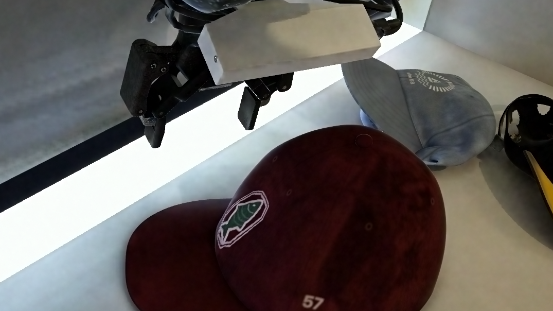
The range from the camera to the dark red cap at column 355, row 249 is 0.583 m.
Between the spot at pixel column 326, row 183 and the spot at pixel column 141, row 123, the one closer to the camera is the spot at pixel column 326, row 183.
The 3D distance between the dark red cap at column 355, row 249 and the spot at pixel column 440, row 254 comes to 0.095 m.
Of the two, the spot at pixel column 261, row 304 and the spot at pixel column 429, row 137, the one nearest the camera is the spot at pixel column 261, row 304.
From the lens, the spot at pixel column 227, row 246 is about 0.615 m away.
